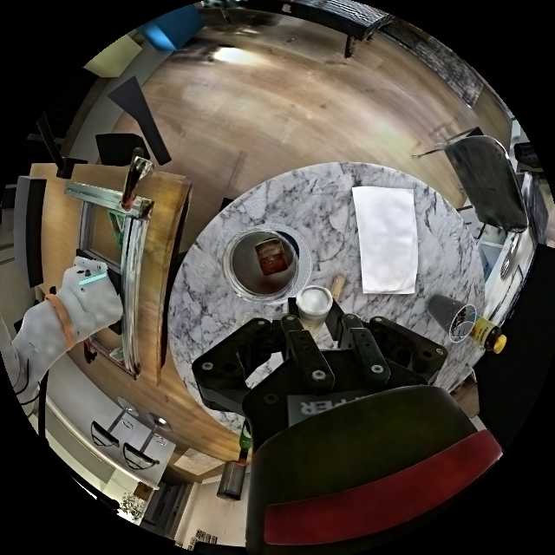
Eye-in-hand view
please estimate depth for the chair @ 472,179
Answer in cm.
45.8
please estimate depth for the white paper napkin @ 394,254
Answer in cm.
38.1
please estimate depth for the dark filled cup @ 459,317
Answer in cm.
31.6
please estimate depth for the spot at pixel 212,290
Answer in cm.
43.6
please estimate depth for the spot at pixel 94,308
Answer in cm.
28.4
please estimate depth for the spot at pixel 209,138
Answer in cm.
98.0
